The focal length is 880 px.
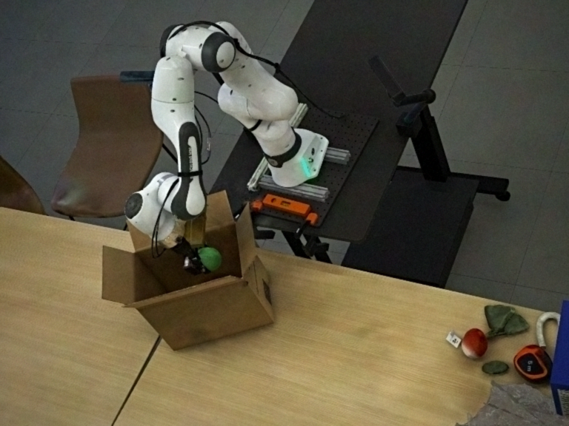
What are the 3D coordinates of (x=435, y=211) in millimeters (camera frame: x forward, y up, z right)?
(3733, 8, 643)

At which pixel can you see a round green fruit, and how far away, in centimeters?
(210, 254), 251.6 centimeters

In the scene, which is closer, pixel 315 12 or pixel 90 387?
pixel 90 387

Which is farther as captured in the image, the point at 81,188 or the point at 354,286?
the point at 81,188

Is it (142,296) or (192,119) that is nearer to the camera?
(192,119)

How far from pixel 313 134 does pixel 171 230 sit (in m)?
0.65

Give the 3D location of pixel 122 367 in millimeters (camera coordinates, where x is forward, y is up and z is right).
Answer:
(2741, -484, -507)

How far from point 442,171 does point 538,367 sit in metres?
1.73

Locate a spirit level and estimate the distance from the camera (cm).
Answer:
[297, 210], 273.0 cm

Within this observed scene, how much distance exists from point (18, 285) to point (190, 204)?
3.696 feet

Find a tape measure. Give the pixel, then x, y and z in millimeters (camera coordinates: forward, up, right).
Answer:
(535, 370), at (2243, -405, 642)

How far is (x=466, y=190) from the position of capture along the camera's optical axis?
12.654 ft

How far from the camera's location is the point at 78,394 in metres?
2.73

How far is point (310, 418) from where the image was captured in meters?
2.42

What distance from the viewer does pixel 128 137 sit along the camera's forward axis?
3771 mm

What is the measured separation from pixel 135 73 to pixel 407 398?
1218 mm

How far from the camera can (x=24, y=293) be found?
3.08 metres

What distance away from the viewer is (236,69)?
2.40m

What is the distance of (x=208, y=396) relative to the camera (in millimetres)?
2572

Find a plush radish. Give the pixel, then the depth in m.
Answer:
(471, 342), 2.319 m

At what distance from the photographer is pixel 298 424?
2.42 m
